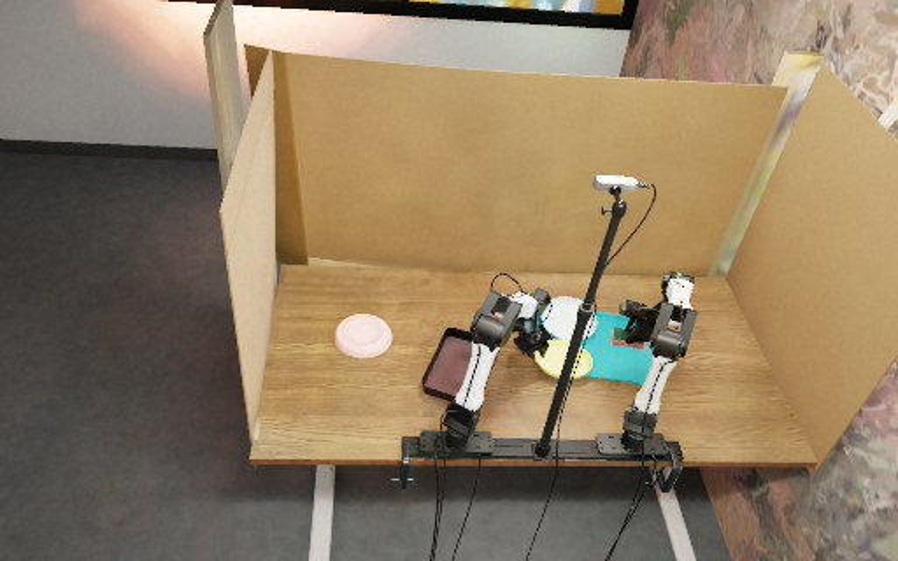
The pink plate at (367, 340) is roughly 0.19m across.
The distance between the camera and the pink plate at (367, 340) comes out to 2.41m.
